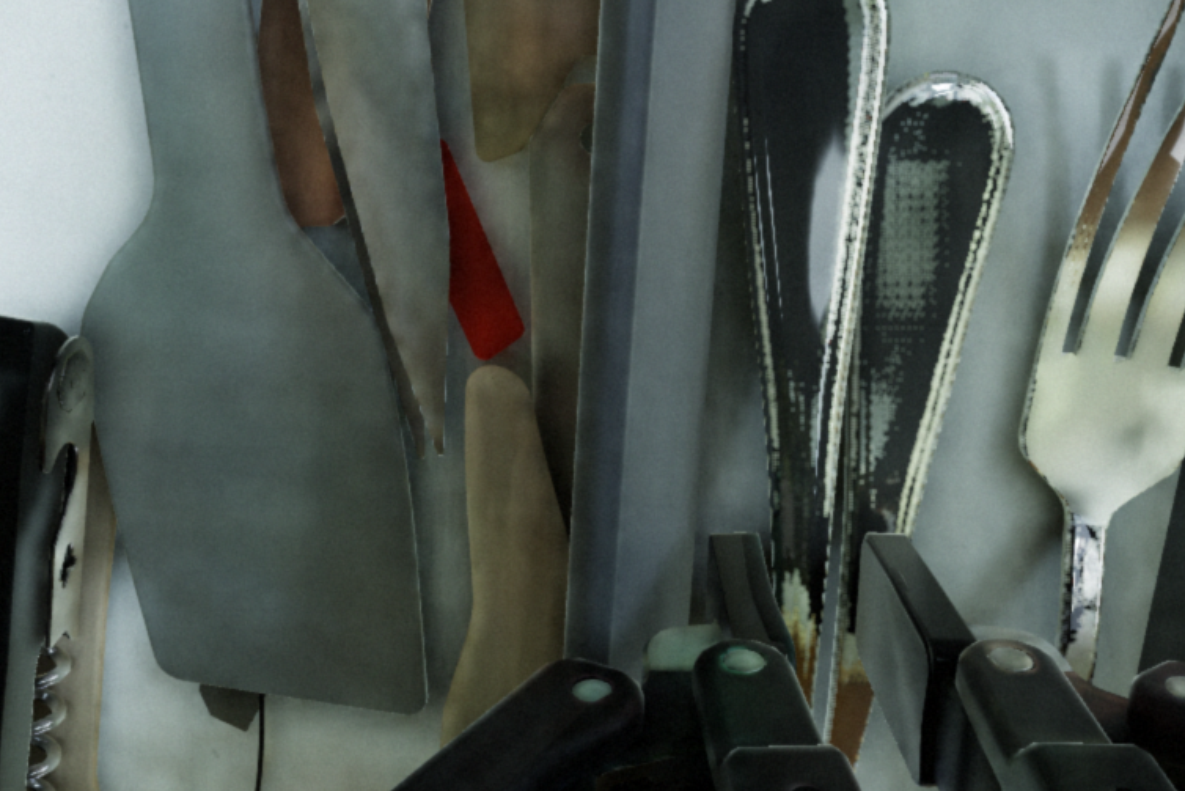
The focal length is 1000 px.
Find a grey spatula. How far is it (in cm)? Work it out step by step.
Location: (236, 596)
Opposite edges: (94, 358), (369, 308)
Size in pixels = √((369 − 94)² + (358 − 308)²) = 280 px
Physical size ≈ 4.8 cm
Distance from the camera = focal length × physical size / size in pixels = 1000 × 4.8 / 280 = 17.1 cm
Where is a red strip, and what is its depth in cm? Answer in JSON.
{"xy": [483, 298], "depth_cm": 17.3}
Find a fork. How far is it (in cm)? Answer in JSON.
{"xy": [1102, 426], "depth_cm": 16.9}
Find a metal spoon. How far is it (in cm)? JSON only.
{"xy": [786, 33], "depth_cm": 15.2}
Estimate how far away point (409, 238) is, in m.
0.166
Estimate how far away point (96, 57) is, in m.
0.165
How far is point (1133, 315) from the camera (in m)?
0.167
